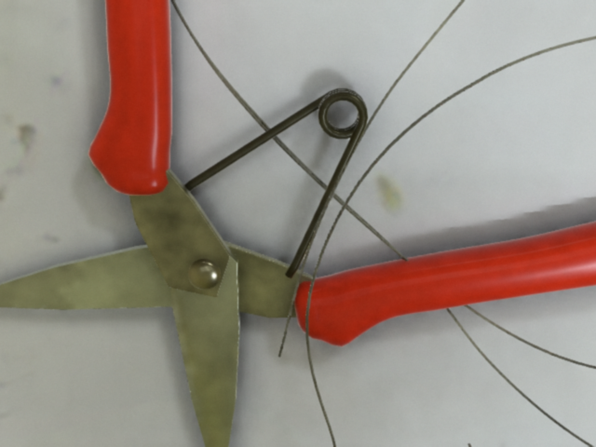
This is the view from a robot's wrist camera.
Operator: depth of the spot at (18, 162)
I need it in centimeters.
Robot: ~21.9 centimeters
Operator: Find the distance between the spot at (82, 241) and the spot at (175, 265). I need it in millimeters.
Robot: ~27 millimeters
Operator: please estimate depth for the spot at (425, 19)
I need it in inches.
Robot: ~8.1 inches
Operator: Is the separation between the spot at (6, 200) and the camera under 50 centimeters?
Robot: yep
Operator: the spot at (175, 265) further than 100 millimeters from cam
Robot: yep
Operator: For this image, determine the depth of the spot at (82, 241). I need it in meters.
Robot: ~0.226 meters
